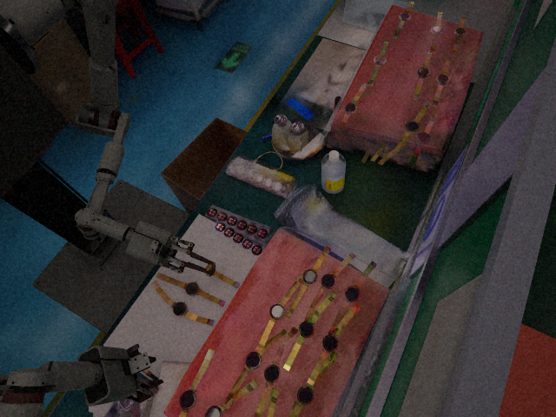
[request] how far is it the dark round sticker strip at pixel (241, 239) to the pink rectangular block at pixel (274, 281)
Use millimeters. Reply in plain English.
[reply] About 189 millimeters apart.
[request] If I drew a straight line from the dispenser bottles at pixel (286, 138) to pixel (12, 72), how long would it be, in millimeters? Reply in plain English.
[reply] Straight line: 698 millimeters.
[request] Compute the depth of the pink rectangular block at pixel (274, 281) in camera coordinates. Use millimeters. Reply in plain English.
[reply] Approximately 940 millimeters.
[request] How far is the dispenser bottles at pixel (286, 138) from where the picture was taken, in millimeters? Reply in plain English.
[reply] The dispenser bottles at pixel (286, 138) sit about 1133 millimeters away.
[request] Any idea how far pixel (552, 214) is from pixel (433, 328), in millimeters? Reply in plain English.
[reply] Looks like 782 millimeters.
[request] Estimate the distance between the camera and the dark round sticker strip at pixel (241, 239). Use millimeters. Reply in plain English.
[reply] Estimated at 1065 millimeters.
